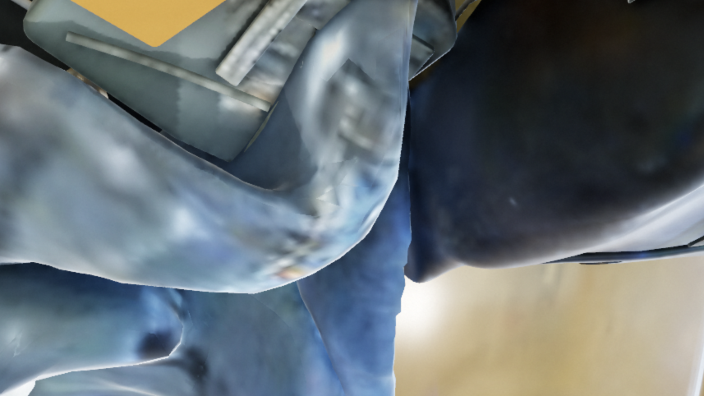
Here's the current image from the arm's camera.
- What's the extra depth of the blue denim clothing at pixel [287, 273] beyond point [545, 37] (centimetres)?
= 6.2
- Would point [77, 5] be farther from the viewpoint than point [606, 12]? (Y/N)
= Y
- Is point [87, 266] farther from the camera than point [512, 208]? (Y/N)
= Y
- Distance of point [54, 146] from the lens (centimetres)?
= 36.6
